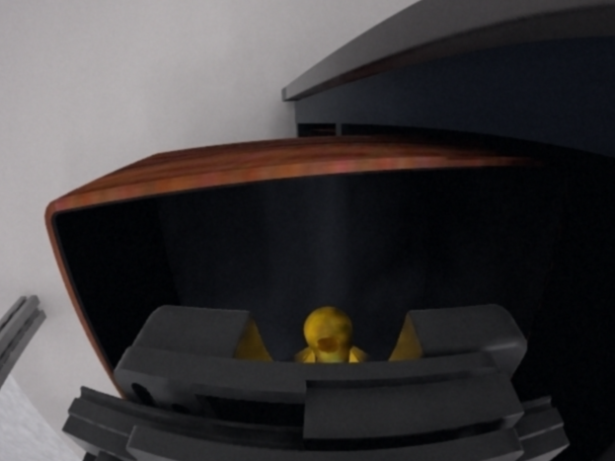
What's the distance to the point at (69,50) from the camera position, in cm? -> 24.1
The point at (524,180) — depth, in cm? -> 12.7
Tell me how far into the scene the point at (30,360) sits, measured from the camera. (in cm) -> 34.7
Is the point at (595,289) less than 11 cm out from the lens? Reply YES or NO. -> NO
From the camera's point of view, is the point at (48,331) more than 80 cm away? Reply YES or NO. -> NO
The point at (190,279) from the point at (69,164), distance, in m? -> 0.259
